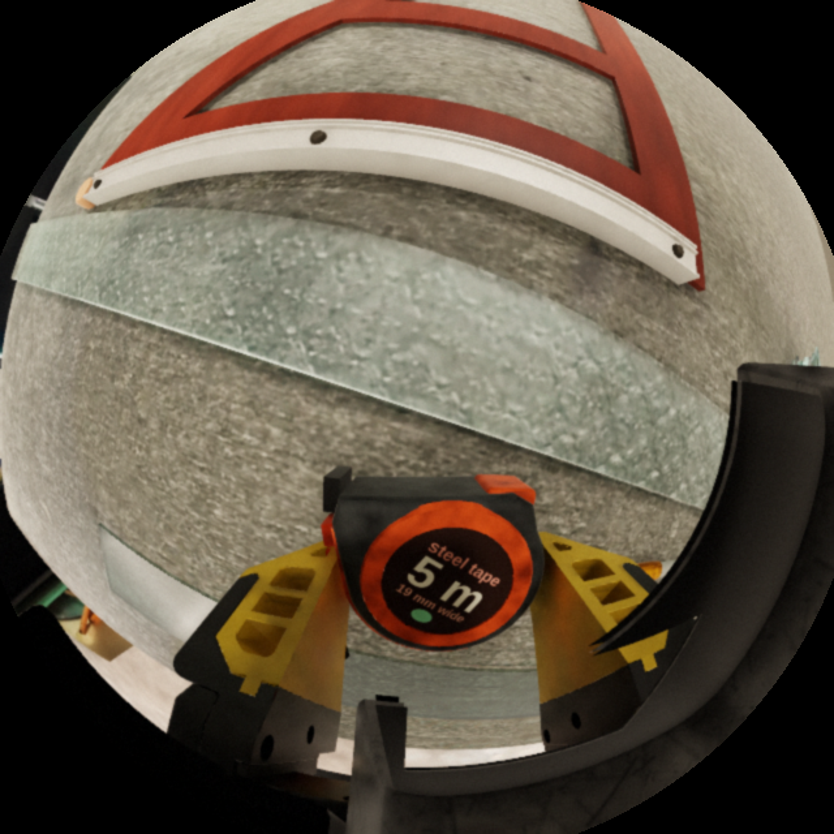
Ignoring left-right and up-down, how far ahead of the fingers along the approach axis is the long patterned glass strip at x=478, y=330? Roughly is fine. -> about 6 centimeters
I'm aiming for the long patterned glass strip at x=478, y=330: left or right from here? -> right
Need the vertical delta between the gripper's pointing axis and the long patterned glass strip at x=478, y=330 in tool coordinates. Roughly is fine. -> up 6 centimeters
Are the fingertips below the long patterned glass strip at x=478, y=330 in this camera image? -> yes
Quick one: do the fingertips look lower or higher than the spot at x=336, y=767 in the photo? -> higher
